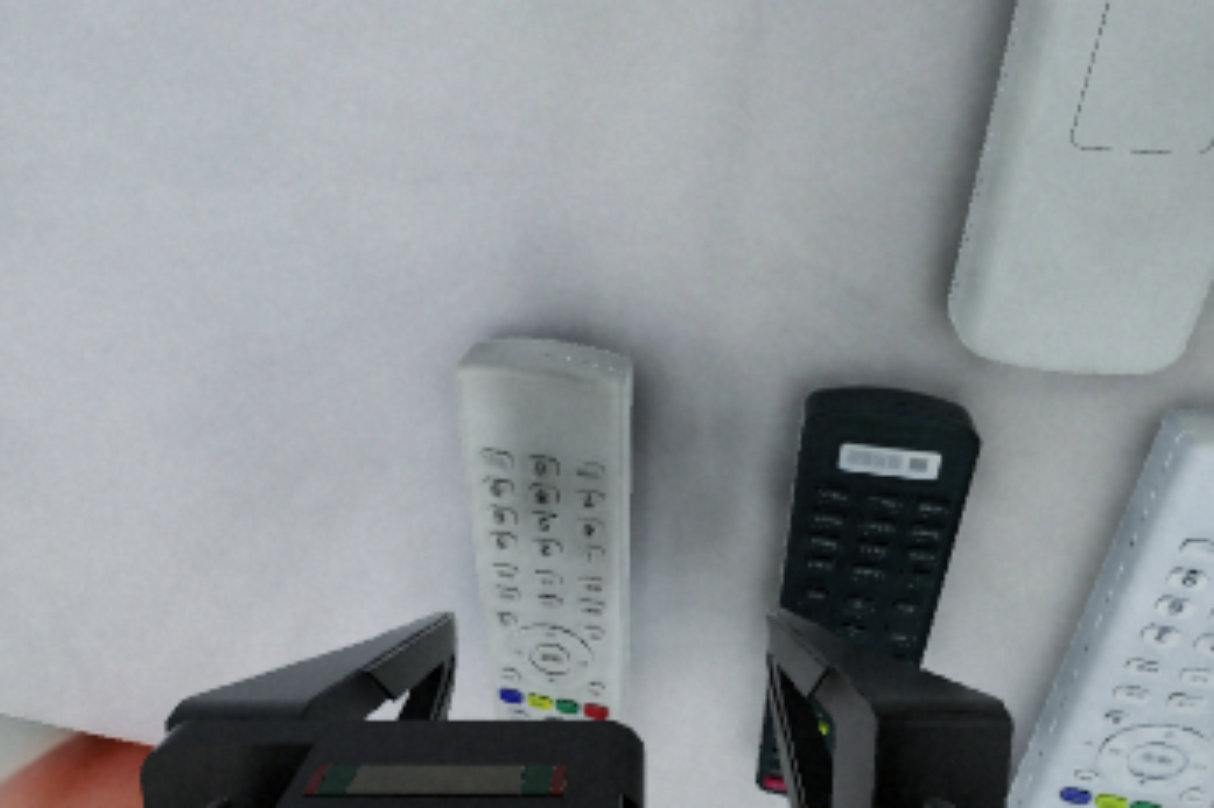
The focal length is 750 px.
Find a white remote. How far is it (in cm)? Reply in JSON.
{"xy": [526, 452], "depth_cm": 21.5}
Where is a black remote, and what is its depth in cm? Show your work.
Location: (844, 564)
Edges: (791, 494), (954, 538)
Size in the image = √((954 - 791)² + (538 - 494)²) = 169 px
Real size ≈ 4.6 cm
Distance from the camera = focal length · real size / size in the image = 750 · 4.6 / 169 = 20.4 cm
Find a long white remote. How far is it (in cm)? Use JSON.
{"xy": [1187, 568], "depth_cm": 19.4}
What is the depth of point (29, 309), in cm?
25.3
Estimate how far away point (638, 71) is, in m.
0.183
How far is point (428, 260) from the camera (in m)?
0.217
